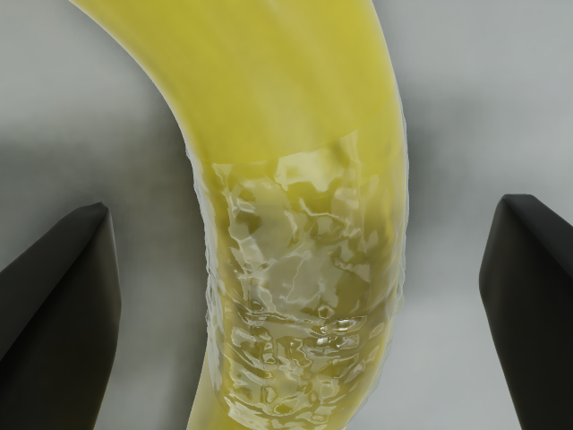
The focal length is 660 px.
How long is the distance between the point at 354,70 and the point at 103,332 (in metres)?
0.057

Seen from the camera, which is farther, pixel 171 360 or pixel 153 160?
pixel 171 360

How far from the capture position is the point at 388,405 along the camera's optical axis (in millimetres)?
186

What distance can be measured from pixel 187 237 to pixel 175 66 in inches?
2.33

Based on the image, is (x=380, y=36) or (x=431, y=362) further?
(x=431, y=362)

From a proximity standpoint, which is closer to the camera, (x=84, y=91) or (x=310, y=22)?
(x=310, y=22)

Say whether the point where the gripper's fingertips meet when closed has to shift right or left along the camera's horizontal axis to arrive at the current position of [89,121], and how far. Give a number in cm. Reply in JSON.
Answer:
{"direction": "left", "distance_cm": 3.8}

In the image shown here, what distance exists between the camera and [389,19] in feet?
0.399

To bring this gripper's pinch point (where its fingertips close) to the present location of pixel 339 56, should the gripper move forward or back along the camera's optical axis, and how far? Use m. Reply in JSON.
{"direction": "back", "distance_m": 0.036}

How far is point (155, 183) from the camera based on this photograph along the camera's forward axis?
12.9cm

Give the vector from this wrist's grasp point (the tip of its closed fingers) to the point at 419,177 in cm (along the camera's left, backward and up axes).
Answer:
(-2.6, -2.3, 1.4)

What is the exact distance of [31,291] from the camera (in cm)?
8.7

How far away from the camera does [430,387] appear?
18.6cm

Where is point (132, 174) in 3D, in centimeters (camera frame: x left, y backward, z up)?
(2.9, -12.7, 0.8)

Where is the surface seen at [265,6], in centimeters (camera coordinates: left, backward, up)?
(0.2, -7.8, 2.5)

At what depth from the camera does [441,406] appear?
19.2 centimetres

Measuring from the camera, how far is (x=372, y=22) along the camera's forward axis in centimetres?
9.0

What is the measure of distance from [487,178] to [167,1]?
0.093m

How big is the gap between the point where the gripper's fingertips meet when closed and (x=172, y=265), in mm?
35

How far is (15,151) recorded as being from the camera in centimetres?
11.9

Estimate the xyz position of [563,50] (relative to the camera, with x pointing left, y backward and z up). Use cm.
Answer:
(-5.6, -13.4, 3.3)

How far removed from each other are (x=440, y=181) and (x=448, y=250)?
21 mm

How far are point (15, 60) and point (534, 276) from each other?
8.9cm

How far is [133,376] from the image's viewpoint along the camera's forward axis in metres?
0.157

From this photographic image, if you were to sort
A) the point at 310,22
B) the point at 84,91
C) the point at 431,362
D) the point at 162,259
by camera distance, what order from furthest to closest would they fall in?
the point at 431,362 → the point at 162,259 → the point at 84,91 → the point at 310,22

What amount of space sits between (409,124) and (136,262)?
6.3cm

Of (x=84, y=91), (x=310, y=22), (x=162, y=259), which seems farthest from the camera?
(x=162, y=259)
